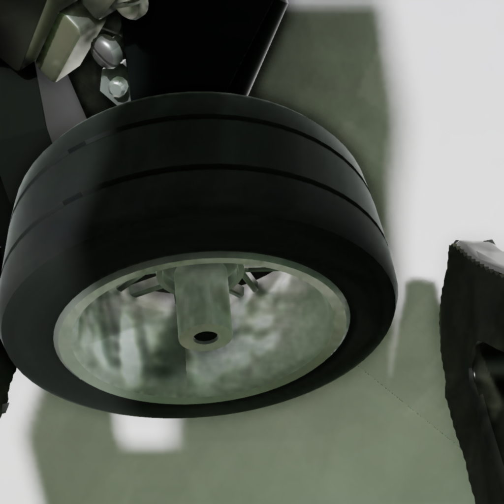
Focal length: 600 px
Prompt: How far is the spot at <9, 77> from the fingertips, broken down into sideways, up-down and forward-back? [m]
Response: left by 0.028 metres; up by 0.024 metres; forward by 0.013 metres

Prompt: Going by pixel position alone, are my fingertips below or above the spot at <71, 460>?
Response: above

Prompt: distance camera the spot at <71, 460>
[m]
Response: approx. 0.129 metres

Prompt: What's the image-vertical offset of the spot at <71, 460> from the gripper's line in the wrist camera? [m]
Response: down by 0.060 metres

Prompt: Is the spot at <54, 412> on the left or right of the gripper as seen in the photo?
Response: left

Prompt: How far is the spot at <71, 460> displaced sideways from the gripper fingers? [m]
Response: left by 0.035 metres

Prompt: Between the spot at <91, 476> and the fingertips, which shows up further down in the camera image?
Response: the spot at <91, 476>

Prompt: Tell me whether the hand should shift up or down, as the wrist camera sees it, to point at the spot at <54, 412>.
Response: down

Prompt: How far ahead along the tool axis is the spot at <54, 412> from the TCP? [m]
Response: approx. 0.023 metres

